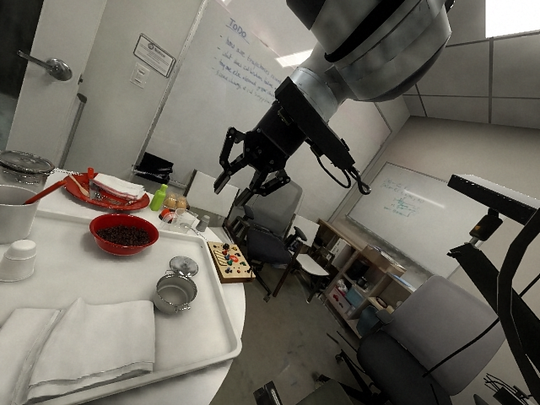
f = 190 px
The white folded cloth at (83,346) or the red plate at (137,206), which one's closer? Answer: Between the red plate at (137,206) and the white folded cloth at (83,346), the one that comes first in depth is the white folded cloth.
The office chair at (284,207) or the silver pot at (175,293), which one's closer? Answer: Between the silver pot at (175,293) and the office chair at (284,207), the one that comes first in depth is the silver pot.
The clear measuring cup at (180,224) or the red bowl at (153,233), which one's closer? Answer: Between the red bowl at (153,233) and the clear measuring cup at (180,224), the one that comes first in depth is the red bowl.
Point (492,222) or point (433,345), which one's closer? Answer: Between point (433,345) and point (492,222), the one that comes first in depth is point (492,222).
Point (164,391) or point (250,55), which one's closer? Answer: Between point (250,55) and point (164,391), the one that comes first in depth is point (164,391).
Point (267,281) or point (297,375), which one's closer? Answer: Between point (297,375) and point (267,281), the one that comes first in depth is point (297,375).
